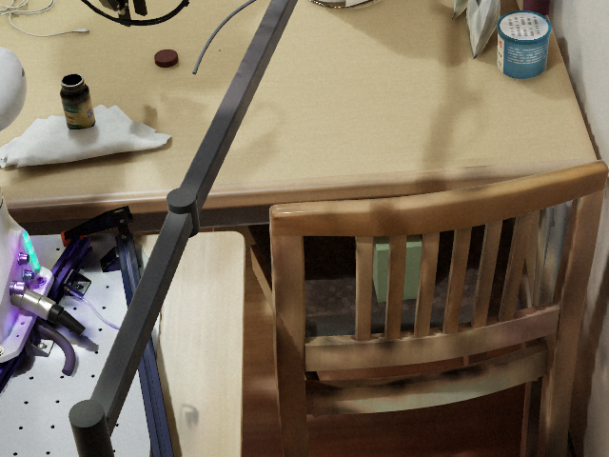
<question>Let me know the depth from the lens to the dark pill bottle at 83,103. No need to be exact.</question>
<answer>202 cm</answer>
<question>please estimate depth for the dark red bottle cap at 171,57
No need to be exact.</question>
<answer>220 cm</answer>
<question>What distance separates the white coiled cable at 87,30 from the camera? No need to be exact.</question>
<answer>229 cm</answer>
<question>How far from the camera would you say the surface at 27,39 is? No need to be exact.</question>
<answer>229 cm</answer>
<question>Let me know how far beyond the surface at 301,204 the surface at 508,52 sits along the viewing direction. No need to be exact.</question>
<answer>33 cm</answer>
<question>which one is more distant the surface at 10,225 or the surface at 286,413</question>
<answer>The surface at 286,413</answer>
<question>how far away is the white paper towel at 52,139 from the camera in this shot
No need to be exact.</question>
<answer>203 cm</answer>
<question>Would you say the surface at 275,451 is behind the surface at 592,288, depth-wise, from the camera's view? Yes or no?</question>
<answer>Yes</answer>
